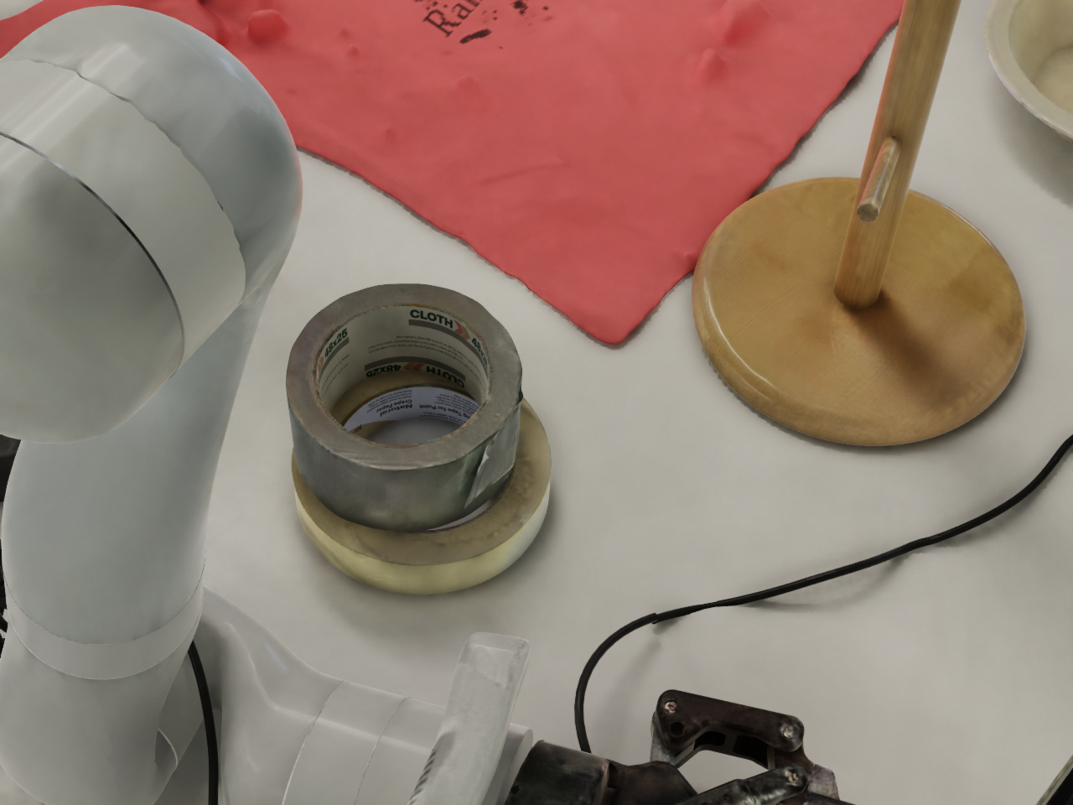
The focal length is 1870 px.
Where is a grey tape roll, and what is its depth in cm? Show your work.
Location: (369, 329)
Edges: (404, 283), (404, 531)
Size in the image = 531 − 283 = 248 px
True size ≈ 11.3 cm
Depth = focal length × true size / size in the image = 1870 × 11.3 / 248 = 85.2 cm
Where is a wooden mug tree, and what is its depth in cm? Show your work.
Location: (843, 259)
Edges: (695, 265), (957, 211)
Size in the image = √((957 − 695)² + (265 − 211)²) = 268 px
True size ≈ 14.1 cm
Depth = focal length × true size / size in the image = 1870 × 14.1 / 268 = 98.4 cm
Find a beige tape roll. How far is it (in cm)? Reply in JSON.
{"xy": [526, 510], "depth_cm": 83.1}
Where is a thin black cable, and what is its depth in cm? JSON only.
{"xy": [936, 537], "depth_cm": 85.4}
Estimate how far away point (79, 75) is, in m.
0.465
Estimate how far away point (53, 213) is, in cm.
44.4
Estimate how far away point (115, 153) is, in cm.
45.7
